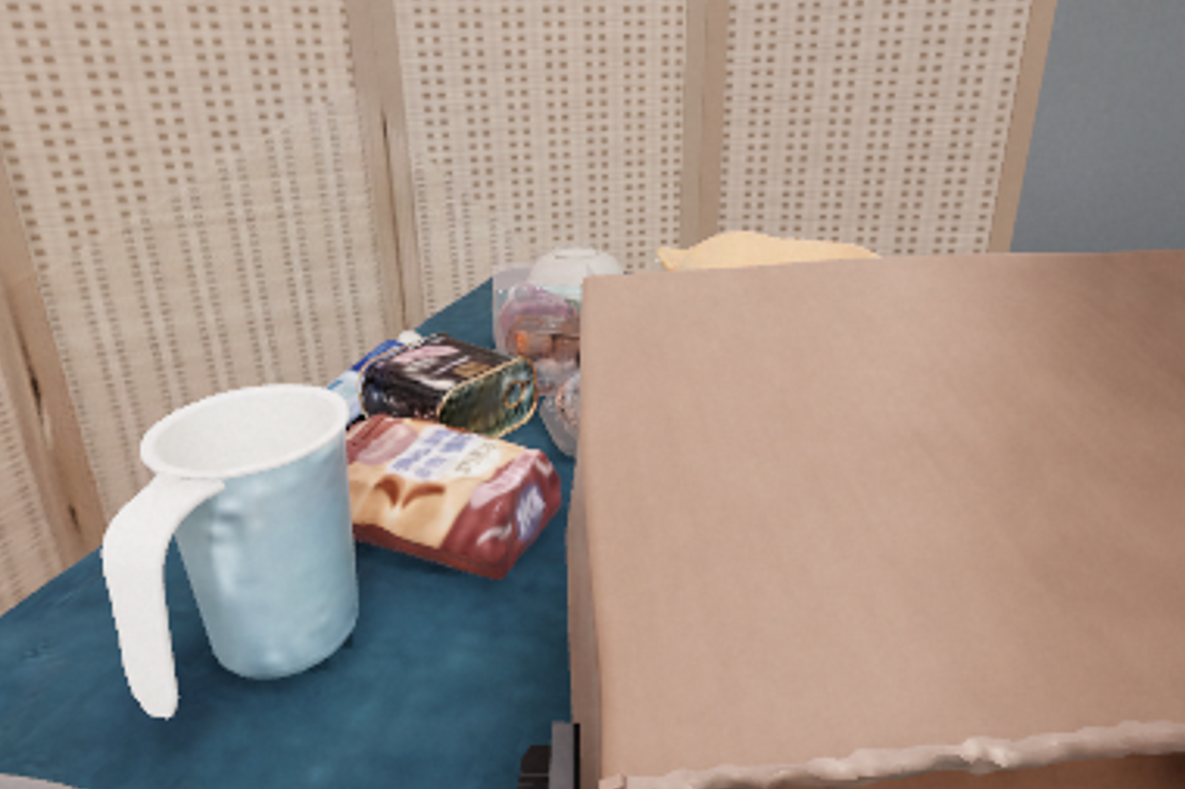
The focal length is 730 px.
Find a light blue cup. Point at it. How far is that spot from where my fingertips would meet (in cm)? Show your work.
Where the fingertips would meet: at (588, 776), depth ≈ 17.2 cm
Light blue cup: at (238, 534), depth ≈ 27.7 cm
Forward = object depth − fingertip depth = 27.7 − 17.2 = 10.5 cm
Right of the fingertips ≈ -12.9 cm
Down from the fingertips ≈ -2.9 cm
Total distance = √(forward² + right² + down²) = √(10.5² + (-12.9)² + (-2.9)²) = 16.9 cm
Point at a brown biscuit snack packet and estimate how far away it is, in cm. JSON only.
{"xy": [488, 481], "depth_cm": 37.1}
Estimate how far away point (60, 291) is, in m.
0.947
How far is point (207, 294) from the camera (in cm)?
103.0
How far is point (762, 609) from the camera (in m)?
0.133
